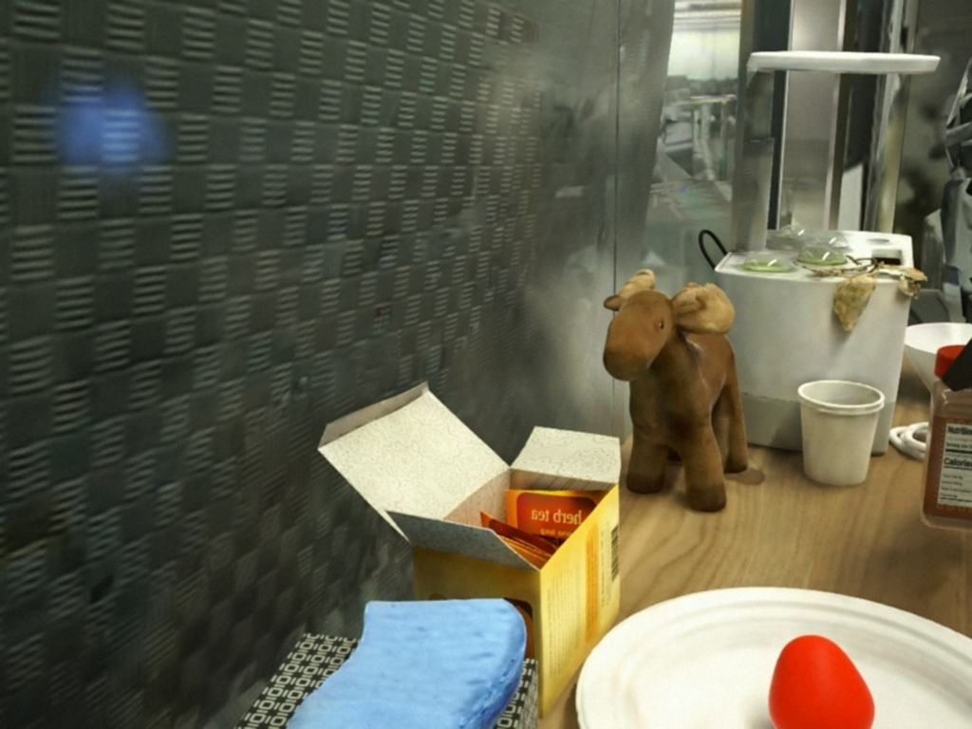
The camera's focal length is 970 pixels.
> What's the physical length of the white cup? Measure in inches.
3.3
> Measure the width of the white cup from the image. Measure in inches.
2.0
